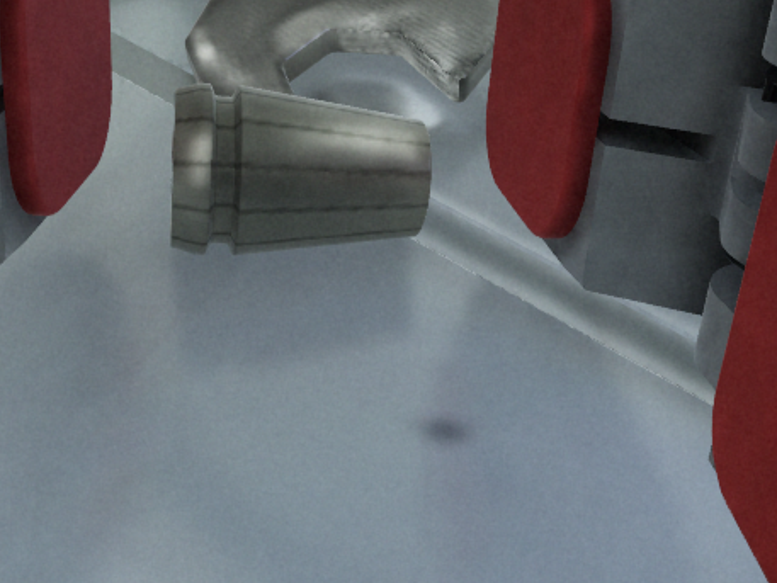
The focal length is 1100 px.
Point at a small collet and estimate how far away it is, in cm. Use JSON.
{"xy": [272, 152], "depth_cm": 13.8}
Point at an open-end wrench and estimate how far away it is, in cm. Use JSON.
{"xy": [448, 19], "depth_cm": 17.8}
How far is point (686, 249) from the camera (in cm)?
10.7
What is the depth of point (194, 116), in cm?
13.8
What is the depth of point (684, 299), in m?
0.11
